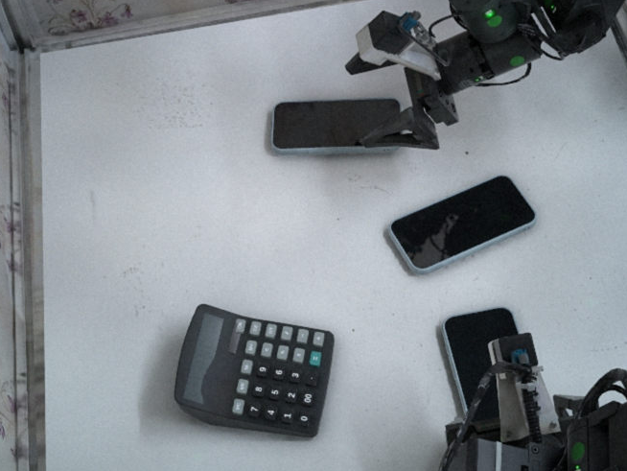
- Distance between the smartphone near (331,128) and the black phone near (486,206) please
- 21 cm
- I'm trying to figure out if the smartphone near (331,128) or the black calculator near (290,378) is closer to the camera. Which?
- the black calculator
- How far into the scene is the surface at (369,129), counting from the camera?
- 139 cm
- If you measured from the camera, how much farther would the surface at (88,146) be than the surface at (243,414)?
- 24 cm
